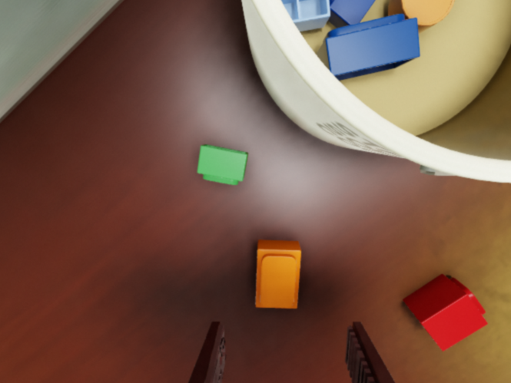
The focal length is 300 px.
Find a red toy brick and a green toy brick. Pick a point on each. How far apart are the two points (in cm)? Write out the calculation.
Red toy brick: pixel (460, 308), depth ≈ 21.5 cm
Green toy brick: pixel (227, 166), depth ≈ 20.3 cm
Gap in the image plane ≈ 19.3 cm
Depth gap = 21.5 - 20.3 = 1.2 cm
Straight-line distance = √(gap in the image plane² + depth gap²) = √(19.3² + 1.2²) = 19.3 cm
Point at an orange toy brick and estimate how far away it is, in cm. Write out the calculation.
Pixel: (276, 278)
Edges: (277, 307), (279, 240)
Size in pixels = √((279 - 277)² + (307 - 240)²) = 67 px
Real size ≈ 4.9 cm
Depth = focal length · real size / size in pixels = 300 · 4.9 / 67 = 21.9 cm
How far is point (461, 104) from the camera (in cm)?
19.5
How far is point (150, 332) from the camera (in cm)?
25.4
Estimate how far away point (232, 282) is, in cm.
24.3
